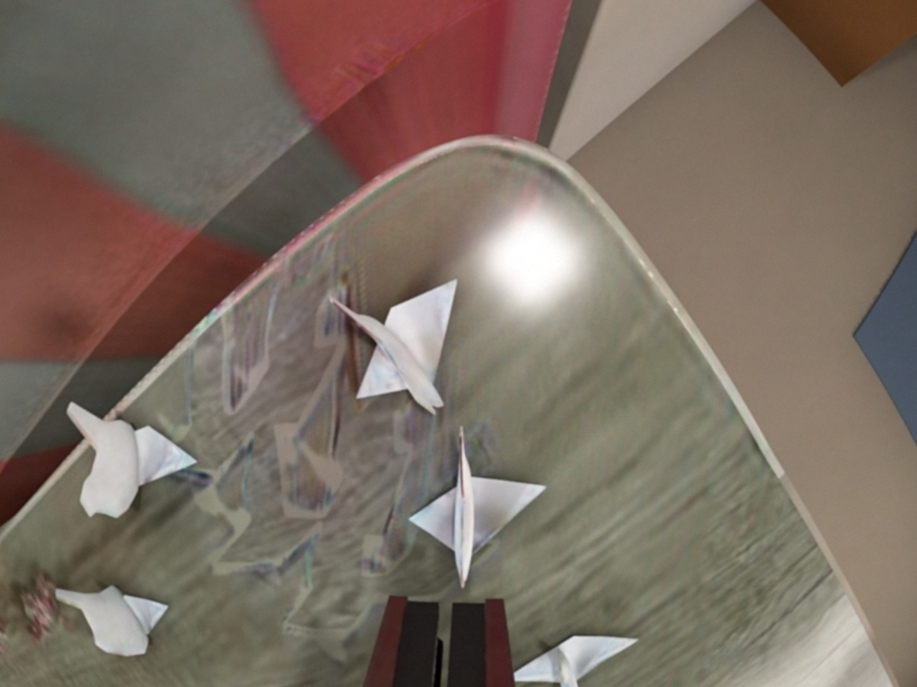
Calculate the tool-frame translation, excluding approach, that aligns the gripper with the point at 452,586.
4mm left, 54mm down
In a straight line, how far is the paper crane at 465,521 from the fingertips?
47mm
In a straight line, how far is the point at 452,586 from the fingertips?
82mm
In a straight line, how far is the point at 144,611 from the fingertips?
188mm
